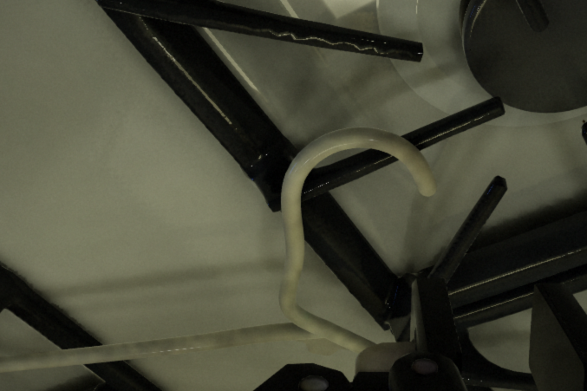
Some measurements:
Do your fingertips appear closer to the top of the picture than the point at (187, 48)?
No
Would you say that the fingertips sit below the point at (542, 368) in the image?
No
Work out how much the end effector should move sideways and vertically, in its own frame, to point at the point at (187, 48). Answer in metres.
Left 0.092m and up 0.051m
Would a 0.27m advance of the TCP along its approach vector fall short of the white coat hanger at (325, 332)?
No
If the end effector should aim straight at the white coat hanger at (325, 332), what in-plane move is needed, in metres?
Left 0.045m and down 0.071m
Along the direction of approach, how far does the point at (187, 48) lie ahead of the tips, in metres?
0.111m
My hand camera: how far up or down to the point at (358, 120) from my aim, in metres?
Up 0.018m
